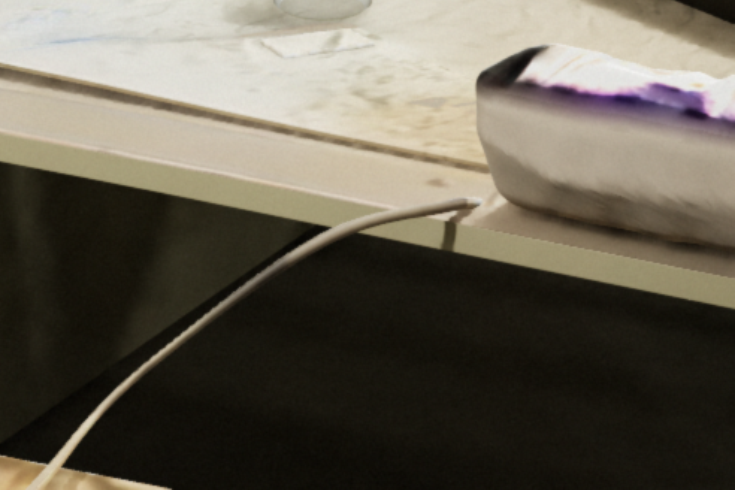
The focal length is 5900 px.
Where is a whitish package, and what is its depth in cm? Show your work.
Pixel: (670, 172)
Edge pixels: (594, 223), (623, 61)
Span in the image = sqrt((623 - 594)^2 + (223 - 61)^2) = 165 px
True span ≈ 11.8 cm
Distance = focal length * true span / span in the image = 5900 * 11.8 / 165 = 421.9 cm
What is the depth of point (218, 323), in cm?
613.1
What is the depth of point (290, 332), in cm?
610.4
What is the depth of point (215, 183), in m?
4.236
